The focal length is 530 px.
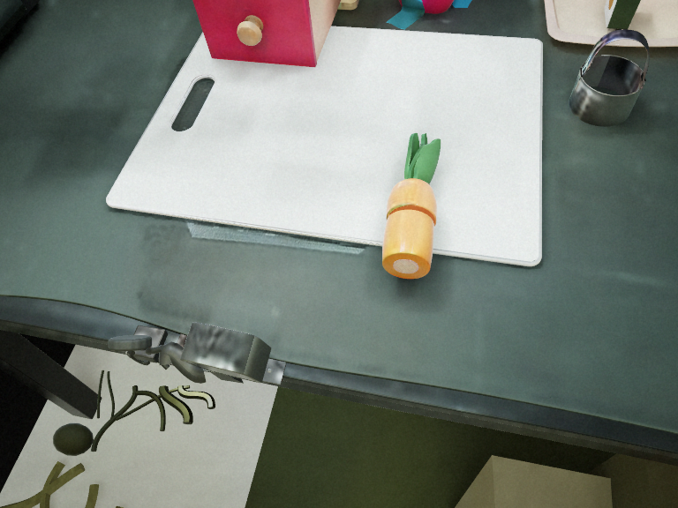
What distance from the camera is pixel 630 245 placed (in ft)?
1.341

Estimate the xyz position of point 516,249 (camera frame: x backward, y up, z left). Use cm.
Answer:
(-40.7, 0.4, -13.4)

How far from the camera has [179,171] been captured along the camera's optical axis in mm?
474

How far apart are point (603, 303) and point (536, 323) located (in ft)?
0.168

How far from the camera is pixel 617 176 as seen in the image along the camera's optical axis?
0.446m

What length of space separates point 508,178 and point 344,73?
19.9 centimetres

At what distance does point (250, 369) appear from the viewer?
1.080 feet

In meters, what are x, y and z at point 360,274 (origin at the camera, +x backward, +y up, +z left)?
(-0.409, -0.016, -0.016)

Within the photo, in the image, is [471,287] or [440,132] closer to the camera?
[471,287]

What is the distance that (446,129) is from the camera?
48.2 centimetres

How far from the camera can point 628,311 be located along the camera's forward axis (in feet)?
1.243

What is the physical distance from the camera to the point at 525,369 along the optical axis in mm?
360

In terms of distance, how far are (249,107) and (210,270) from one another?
0.600 feet

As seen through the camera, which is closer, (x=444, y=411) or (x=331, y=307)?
(x=444, y=411)

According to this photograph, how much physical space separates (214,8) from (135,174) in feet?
0.584

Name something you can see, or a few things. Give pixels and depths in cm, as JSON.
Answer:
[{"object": "white cutting board", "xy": [482, 115], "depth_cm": 48.9}, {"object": "orange cylinder", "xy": [406, 232], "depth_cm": 37.5}, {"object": "metal biscuit cutter", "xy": [595, 75], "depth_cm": 49.8}]

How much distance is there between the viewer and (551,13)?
1.825 feet

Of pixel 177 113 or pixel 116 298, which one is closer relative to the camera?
pixel 116 298
